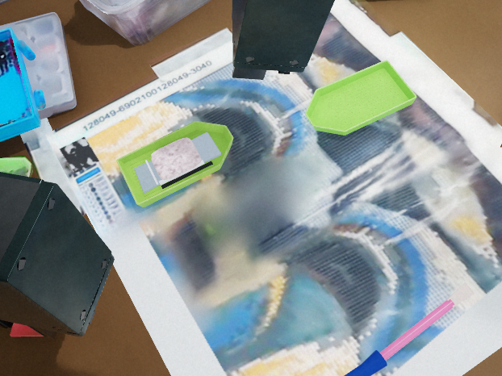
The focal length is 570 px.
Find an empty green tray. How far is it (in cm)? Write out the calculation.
Position in the image: (333, 99)
Edge pixels: (310, 121), (402, 79)
Size in the image = √((402 - 310)² + (121 - 79)²) = 101 px
Actual size ≈ 8.9 cm
Distance = focal length · actual size / size in the image = 570 · 8.9 / 101 = 50.2 cm
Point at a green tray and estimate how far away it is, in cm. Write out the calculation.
Position in the image: (130, 177)
Edge pixels: (127, 184), (230, 133)
Size in the image = √((230 - 127)² + (184 - 133)²) = 115 px
Actual size ≈ 9.1 cm
Distance = focal length · actual size / size in the image = 570 · 9.1 / 115 = 45.1 cm
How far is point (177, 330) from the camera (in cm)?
39.4
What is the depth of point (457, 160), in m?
0.457
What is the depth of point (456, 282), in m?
0.403
